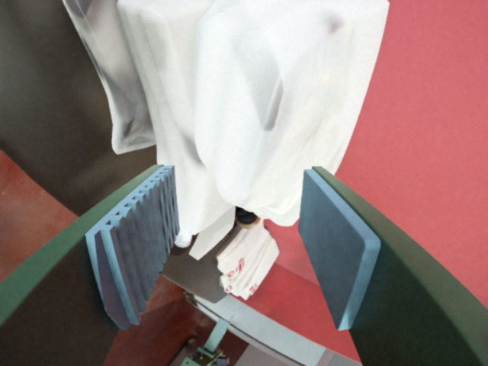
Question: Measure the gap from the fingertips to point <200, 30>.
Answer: ~10.9 cm

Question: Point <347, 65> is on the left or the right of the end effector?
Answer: Right

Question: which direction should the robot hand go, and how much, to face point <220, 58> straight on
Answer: 0.9 cm to the left / 5.6 cm up

